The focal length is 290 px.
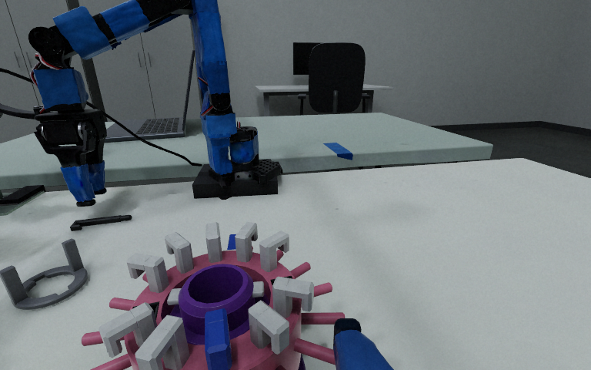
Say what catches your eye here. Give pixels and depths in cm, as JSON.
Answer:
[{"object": "black hooked rod", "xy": [88, 222], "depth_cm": 34.4}, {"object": "laptop", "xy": [172, 127], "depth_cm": 86.4}, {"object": "ring", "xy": [12, 286], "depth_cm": 22.1}, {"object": "cylinder", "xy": [278, 351], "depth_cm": 9.7}]

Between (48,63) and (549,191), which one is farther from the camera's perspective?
(549,191)

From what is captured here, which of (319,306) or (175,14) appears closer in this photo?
(319,306)

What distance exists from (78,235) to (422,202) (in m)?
0.43

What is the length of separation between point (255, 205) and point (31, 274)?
9.29 inches

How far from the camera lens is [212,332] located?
8.8 cm

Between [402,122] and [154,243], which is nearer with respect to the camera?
[154,243]

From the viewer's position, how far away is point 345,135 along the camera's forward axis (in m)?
0.82

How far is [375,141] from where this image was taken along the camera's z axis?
0.75 meters

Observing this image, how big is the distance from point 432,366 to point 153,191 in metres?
0.42

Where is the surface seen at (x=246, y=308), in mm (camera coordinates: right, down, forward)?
(-21, 52, 121)

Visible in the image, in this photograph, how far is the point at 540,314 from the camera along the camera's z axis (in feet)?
0.72

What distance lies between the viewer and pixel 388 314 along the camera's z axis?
220 millimetres

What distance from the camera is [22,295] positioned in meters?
0.23

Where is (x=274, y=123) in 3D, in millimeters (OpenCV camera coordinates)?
(-74, -213, 1007)

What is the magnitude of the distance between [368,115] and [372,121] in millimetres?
154

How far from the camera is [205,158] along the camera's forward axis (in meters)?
0.61

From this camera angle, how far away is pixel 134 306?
0.12 metres
